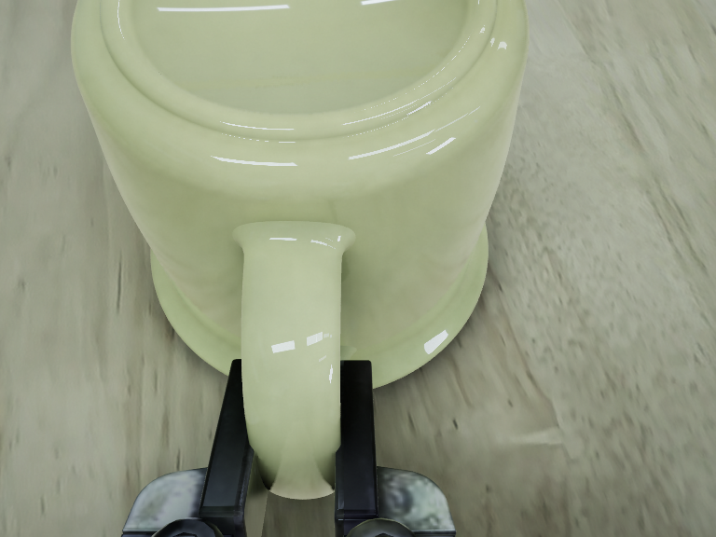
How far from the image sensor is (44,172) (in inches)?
8.14

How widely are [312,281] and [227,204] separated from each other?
0.061ft

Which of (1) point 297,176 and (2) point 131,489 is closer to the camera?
(1) point 297,176

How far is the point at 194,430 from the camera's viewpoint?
170 mm

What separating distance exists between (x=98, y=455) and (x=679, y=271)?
0.17 metres

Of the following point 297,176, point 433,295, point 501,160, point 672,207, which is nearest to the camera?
point 297,176

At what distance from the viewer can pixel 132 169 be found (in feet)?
0.38

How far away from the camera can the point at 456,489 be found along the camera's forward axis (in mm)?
165

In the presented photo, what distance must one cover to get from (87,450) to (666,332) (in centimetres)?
15.7

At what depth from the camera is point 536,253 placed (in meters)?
0.20

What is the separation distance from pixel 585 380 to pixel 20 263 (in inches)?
6.30

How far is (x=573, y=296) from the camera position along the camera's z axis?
19.3 cm

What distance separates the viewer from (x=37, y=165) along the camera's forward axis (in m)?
0.21

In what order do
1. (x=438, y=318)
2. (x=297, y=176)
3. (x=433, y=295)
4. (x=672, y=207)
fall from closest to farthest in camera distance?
(x=297, y=176)
(x=433, y=295)
(x=438, y=318)
(x=672, y=207)

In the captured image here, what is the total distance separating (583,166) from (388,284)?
0.366 ft

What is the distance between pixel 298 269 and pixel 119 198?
0.12 m

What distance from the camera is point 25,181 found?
0.672ft

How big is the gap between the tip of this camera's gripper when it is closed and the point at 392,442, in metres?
0.04

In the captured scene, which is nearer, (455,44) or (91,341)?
(455,44)

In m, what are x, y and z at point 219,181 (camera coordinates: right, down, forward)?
(-0.022, -0.014, 0.105)

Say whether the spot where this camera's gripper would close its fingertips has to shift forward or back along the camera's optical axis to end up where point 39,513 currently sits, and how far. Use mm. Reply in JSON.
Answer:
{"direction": "forward", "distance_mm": 19}

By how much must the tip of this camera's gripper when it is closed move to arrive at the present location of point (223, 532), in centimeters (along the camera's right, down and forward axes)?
(-1.0, 1.6, -3.4)

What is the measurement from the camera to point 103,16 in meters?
0.12

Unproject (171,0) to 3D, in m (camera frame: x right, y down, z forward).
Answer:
(-0.034, -0.048, 0.121)

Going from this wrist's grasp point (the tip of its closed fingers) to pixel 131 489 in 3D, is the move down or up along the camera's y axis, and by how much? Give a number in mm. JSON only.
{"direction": "down", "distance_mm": 28}

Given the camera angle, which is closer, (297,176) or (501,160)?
(297,176)

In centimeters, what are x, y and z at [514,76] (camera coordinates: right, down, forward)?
(2.7, -3.3, 11.6)
